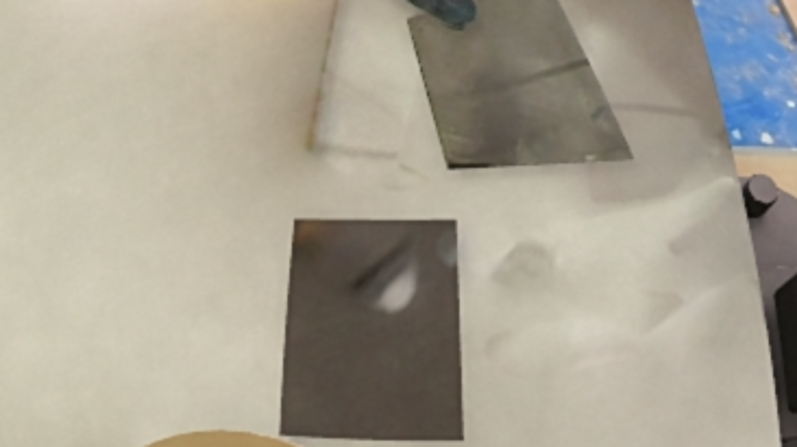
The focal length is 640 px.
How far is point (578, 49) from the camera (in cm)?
37.5
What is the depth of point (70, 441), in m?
0.256
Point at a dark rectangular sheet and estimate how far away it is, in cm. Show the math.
Position in the image: (377, 312)
Edge pixels: (285, 328), (459, 331)
Size in the image = sqrt((459 - 285)**2 + (331 - 328)**2) = 174 px
Physical size ~ 8.2 cm
Depth = focal length * physical size / size in the image = 640 * 8.2 / 174 = 30.2 cm
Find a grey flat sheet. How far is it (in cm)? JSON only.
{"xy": [517, 88], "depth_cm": 35.9}
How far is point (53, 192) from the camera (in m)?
0.328
